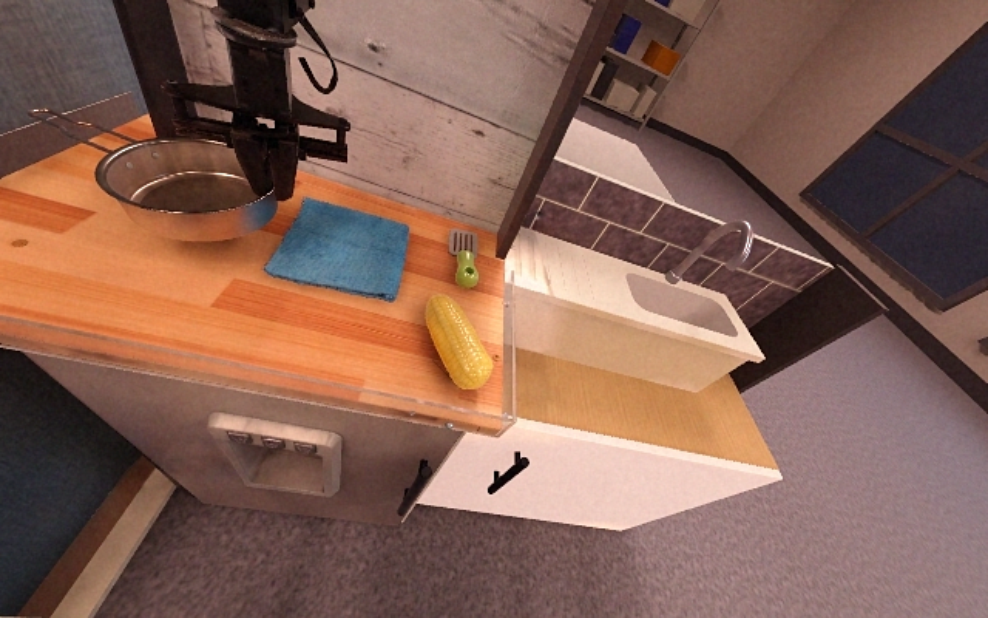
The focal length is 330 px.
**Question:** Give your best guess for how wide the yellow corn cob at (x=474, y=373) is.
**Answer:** I'd say 3.2cm.

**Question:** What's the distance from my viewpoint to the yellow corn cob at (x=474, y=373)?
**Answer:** Close to 24.1cm.

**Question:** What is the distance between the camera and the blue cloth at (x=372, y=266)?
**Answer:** Close to 30.5cm.

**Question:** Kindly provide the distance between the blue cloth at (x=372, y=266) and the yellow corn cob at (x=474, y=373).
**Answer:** My estimate is 14.4cm.

